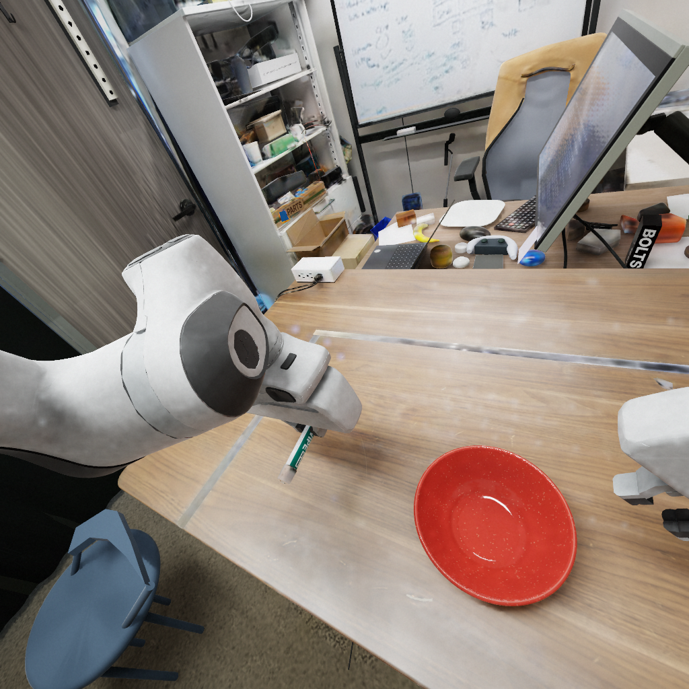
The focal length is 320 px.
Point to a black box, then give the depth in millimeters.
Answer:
(646, 231), 791 millimeters

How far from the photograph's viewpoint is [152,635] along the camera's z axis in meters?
1.220

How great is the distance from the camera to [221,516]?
511 mm

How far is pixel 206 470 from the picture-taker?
58.3 centimetres

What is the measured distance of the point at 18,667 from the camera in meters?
1.273

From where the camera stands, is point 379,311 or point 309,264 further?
point 309,264

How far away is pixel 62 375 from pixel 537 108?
2132mm

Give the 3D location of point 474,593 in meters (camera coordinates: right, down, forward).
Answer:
(0.126, 0.242, 0.315)

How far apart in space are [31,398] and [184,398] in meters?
0.104

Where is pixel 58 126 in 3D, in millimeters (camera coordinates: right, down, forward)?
(-1172, -893, 1328)

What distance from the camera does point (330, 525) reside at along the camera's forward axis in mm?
454

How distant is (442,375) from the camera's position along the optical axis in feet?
1.919

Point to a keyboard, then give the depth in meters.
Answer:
[515, 222], 1.183 meters

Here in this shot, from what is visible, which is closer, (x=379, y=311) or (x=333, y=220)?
(x=379, y=311)

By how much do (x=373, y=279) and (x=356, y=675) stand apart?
118.9 cm

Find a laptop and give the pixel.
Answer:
(381,254)

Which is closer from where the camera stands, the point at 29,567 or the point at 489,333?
the point at 489,333

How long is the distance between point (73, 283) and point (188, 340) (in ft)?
5.406

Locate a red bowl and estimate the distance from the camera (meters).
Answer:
(469, 530), 0.399 meters

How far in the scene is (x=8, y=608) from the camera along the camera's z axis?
1366mm

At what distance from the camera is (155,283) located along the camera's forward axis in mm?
248

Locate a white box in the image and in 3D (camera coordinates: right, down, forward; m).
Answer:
(301, 272), at (-0.128, -0.213, 0.953)
